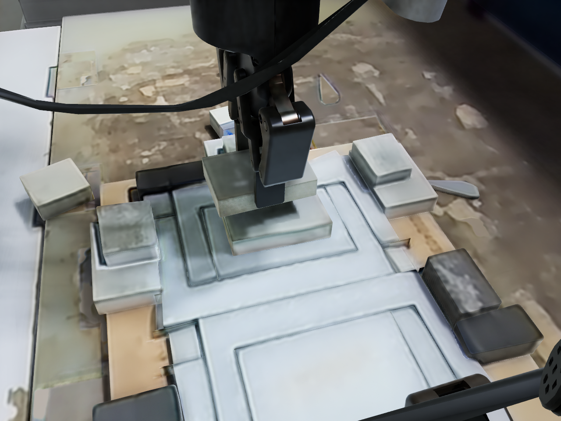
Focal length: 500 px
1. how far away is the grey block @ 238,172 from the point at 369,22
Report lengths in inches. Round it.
20 inches
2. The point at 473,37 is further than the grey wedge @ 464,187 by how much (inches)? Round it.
10 inches
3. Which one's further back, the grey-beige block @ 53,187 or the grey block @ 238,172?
the grey-beige block
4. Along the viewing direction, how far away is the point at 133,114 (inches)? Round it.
23 inches
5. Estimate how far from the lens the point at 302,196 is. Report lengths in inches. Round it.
15 inches
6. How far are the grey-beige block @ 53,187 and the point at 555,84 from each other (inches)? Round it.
24 inches
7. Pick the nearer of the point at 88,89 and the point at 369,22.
the point at 88,89
